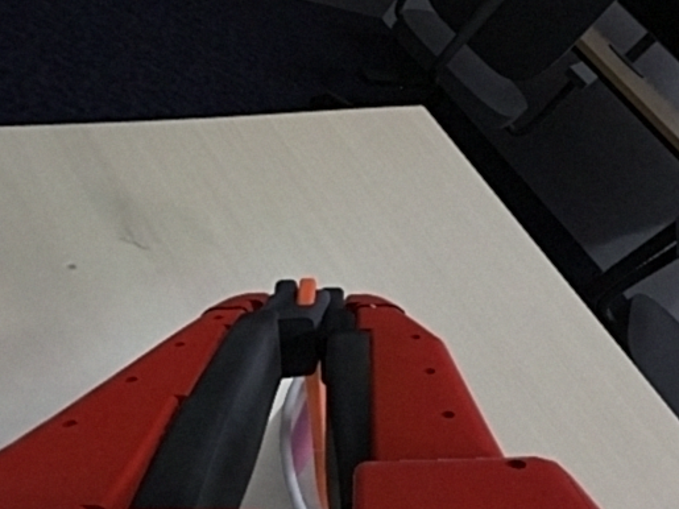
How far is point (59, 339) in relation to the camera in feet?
0.687

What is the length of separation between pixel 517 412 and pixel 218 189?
22.0cm

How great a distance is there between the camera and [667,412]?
0.454m

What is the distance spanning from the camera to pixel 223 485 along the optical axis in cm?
7.0

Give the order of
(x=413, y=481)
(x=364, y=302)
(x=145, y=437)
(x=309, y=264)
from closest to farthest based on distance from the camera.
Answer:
(x=413, y=481)
(x=145, y=437)
(x=364, y=302)
(x=309, y=264)

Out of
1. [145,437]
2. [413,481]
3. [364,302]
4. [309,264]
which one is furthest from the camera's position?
[309,264]

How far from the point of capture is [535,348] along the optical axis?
39.6 cm

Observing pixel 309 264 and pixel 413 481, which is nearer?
pixel 413 481

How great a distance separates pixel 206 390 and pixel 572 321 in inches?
17.36

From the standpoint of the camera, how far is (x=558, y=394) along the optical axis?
375 mm

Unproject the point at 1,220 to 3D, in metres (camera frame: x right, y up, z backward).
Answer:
(-0.129, 0.013, -0.226)

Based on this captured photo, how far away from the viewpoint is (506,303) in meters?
0.412

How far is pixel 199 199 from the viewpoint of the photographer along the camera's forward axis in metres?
0.295

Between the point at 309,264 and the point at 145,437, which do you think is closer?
the point at 145,437

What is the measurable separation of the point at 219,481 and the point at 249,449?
12 mm

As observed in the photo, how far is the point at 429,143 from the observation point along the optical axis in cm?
51.5

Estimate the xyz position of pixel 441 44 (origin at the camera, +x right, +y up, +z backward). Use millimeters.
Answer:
(325, 653, -1706)

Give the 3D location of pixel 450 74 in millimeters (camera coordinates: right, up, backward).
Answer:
(331, 523, -1599)

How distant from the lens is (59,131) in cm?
27.1

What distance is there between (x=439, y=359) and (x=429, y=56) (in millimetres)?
1664

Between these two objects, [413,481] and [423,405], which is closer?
[413,481]

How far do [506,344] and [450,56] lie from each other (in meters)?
1.304

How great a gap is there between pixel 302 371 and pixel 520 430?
0.884 feet
